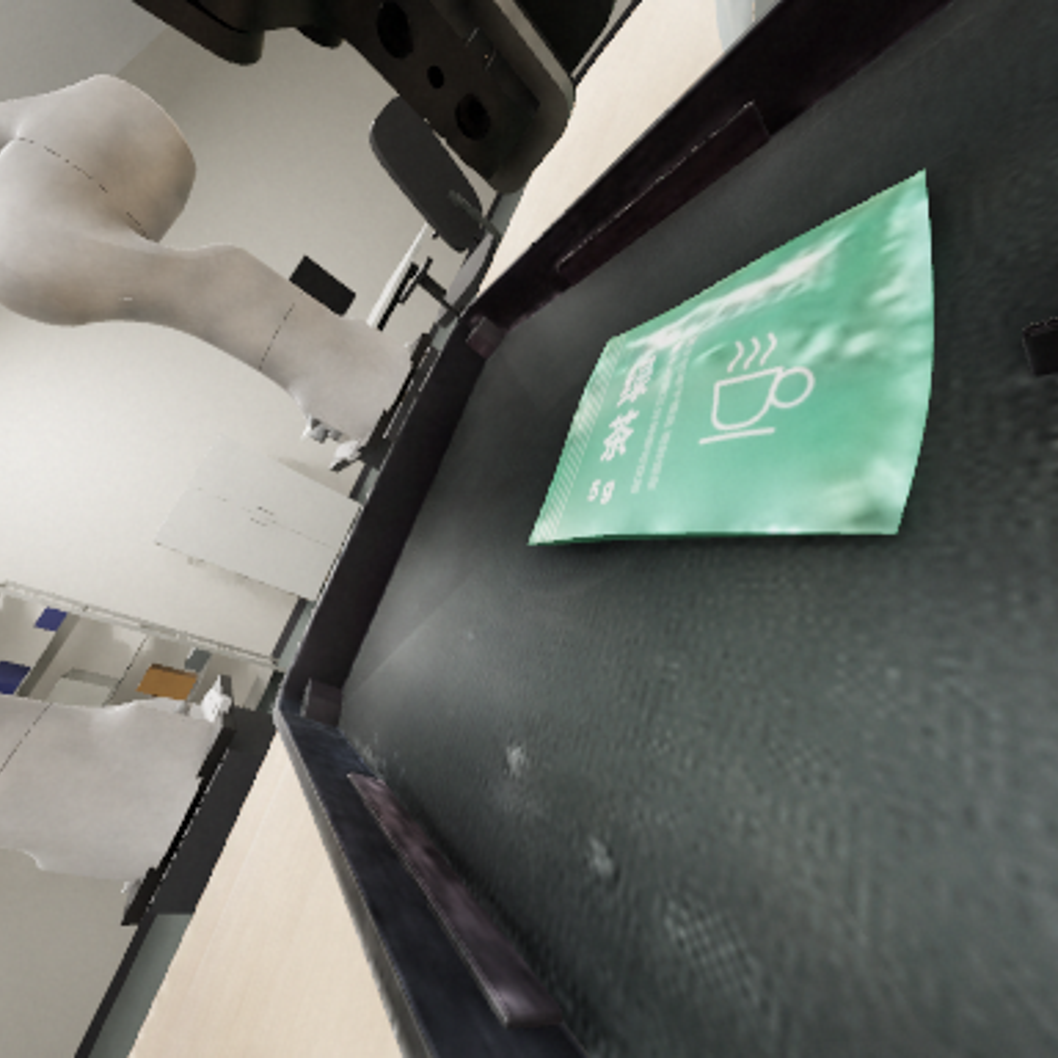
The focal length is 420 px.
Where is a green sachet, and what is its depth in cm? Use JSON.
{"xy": [794, 414], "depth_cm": 9.5}
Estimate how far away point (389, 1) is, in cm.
6.6
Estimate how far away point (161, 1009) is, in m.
0.25
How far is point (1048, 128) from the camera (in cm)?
8.4
